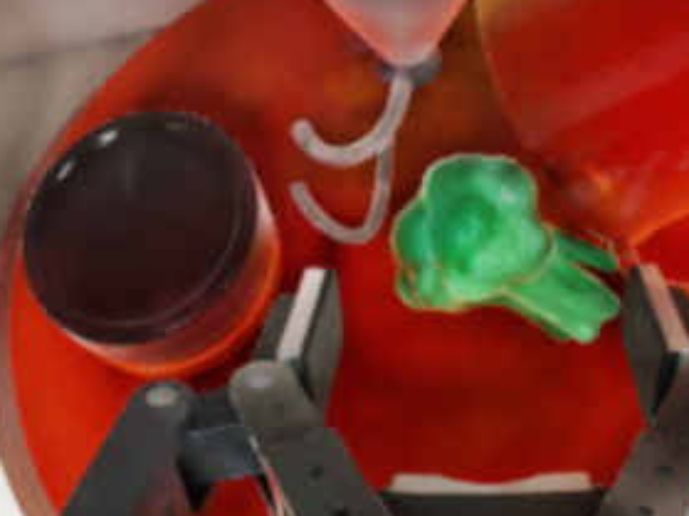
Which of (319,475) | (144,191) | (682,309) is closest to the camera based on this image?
(319,475)

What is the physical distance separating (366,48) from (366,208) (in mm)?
62

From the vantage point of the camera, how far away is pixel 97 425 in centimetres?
20.6

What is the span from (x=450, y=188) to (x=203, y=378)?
94 mm

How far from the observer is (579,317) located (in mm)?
186

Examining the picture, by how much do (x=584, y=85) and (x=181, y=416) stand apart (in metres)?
0.100

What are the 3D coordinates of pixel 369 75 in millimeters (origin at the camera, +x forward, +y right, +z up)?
(257, 8, 62)

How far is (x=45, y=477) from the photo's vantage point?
19.8 centimetres

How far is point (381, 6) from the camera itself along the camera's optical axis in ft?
0.631

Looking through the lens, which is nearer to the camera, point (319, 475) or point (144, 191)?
point (319, 475)

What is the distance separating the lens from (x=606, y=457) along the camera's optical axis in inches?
7.53

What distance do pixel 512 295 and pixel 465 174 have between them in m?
0.035

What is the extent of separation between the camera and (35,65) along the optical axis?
29.3 centimetres

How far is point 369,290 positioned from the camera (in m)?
0.224

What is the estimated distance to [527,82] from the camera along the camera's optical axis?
0.150m

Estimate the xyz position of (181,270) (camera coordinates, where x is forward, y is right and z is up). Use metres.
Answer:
(0.184, -0.039, -0.003)

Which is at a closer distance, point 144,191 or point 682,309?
point 682,309
